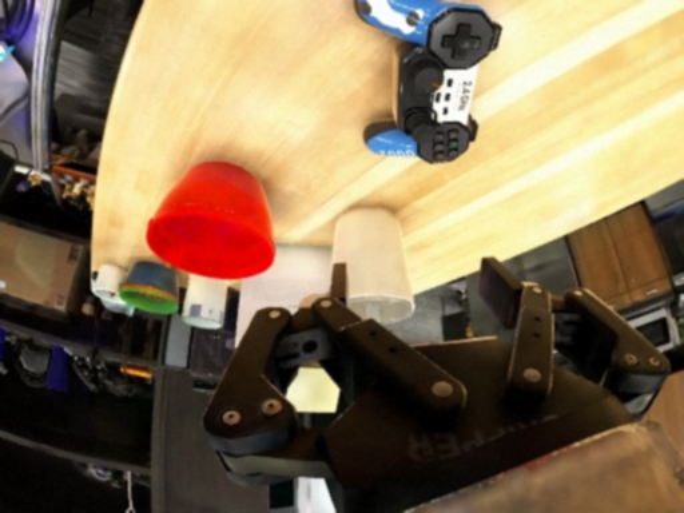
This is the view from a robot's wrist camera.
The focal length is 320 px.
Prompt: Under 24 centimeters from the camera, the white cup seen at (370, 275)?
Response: No.

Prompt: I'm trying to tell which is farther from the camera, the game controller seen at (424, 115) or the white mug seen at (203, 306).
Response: white mug

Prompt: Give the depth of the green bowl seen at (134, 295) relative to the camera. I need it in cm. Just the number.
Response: 54.4

